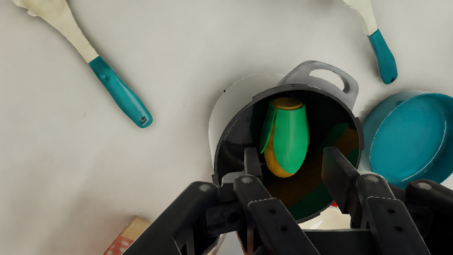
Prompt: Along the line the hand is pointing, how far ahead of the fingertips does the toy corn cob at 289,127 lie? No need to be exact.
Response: 7cm.

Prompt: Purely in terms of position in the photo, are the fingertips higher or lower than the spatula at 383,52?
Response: Lower.

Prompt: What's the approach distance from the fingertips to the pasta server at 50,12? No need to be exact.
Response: 9cm.

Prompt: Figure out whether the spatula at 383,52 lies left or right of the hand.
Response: Right.

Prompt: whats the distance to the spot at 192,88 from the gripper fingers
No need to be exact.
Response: 13cm.

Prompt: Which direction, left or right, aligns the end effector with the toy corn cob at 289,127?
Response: Right.

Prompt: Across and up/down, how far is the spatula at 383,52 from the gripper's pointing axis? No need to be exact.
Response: 10cm right, 6cm up.

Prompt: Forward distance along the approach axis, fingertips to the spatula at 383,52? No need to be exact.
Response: 12cm.

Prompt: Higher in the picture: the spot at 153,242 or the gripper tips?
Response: The gripper tips.

